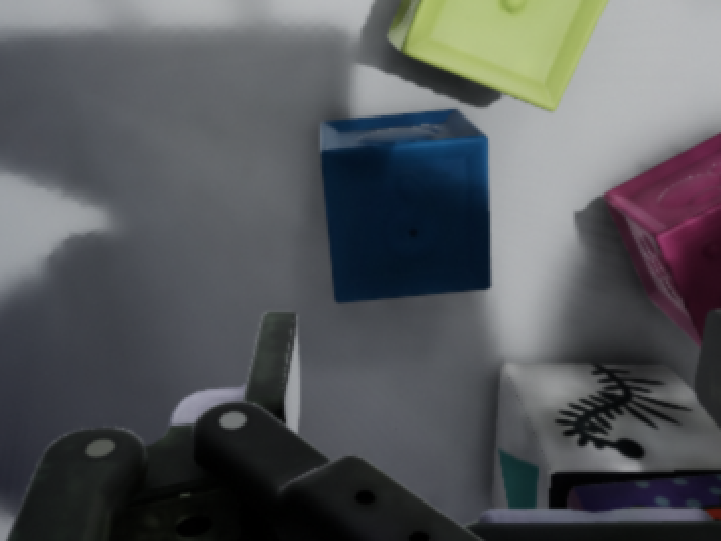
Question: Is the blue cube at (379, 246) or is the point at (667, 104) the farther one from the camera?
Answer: point at (667, 104)

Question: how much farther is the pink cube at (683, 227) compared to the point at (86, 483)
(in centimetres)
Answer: 15.5

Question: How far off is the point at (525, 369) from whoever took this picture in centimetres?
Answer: 32.1

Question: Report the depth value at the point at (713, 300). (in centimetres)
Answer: 26.9

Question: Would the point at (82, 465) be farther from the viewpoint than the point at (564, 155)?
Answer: No.

